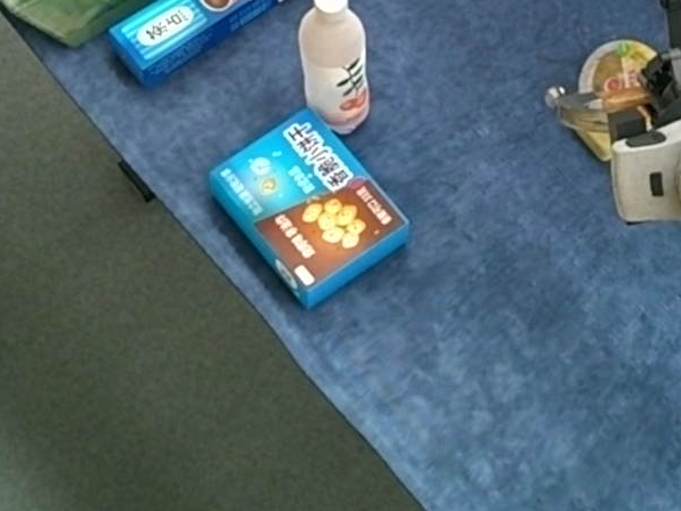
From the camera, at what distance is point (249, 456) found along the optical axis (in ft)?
8.232

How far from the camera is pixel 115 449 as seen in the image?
8.250 ft

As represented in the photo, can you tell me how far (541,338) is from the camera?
1790 millimetres

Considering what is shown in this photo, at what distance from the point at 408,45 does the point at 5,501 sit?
38.34 inches

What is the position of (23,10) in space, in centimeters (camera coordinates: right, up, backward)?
(-32.4, 25.0, -183.4)

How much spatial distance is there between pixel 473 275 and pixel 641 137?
43.4 cm

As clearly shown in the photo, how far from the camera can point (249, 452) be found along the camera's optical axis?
8.239ft

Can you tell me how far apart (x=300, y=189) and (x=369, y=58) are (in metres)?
0.194

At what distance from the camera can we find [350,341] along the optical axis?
5.875 feet

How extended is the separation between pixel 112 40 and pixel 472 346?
0.495m

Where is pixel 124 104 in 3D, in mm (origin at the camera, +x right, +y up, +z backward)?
(-226, 159, -1882)

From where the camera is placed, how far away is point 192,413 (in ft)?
8.304

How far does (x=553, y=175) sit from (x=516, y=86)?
10.8 cm

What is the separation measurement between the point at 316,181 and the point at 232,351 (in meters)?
0.810

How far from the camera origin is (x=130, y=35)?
1858mm

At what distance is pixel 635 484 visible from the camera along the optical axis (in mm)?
1739

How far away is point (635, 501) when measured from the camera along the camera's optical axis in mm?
1733

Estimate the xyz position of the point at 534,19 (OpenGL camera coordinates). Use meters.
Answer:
(0.208, 0.253, -1.911)
